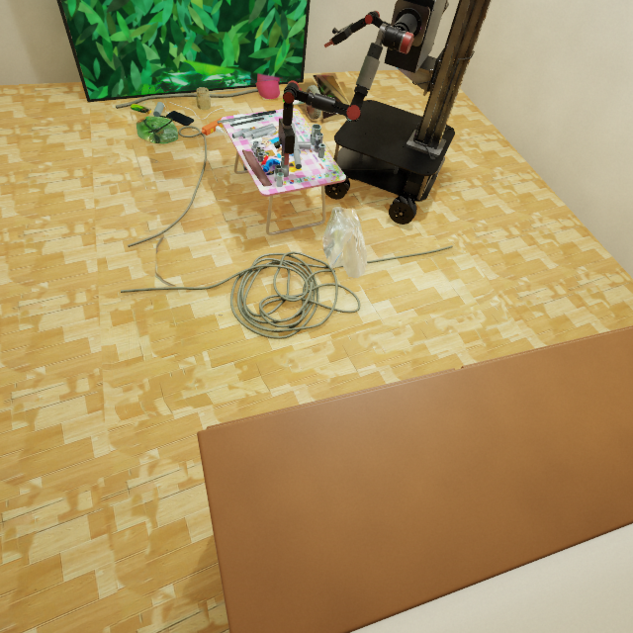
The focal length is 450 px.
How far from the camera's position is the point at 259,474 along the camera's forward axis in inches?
35.66

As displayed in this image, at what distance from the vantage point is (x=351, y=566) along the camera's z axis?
2.712 ft

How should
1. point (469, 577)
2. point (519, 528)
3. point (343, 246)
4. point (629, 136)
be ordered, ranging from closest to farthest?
point (469, 577)
point (519, 528)
point (343, 246)
point (629, 136)

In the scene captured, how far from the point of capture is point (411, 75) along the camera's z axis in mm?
2236

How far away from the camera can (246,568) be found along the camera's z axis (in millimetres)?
807

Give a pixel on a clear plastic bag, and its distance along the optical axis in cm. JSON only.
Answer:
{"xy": [341, 245], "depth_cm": 224.7}

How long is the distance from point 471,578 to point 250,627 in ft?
1.326

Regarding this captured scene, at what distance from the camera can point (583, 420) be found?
3.475 feet

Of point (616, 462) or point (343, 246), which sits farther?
point (343, 246)

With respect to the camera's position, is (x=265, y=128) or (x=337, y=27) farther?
(x=337, y=27)

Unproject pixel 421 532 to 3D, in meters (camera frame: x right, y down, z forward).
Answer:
(0.203, 0.416, 0.874)

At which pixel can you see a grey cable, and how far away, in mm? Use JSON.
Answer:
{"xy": [260, 308], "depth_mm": 2077}

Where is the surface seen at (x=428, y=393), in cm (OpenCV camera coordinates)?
(26.1, 17.8, 105.8)

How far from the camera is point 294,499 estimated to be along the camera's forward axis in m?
0.884

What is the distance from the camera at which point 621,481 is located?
3.220ft

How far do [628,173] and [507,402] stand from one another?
6.841ft

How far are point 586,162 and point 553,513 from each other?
245.2cm

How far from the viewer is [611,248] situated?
8.591ft

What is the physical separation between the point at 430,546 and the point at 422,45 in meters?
2.054
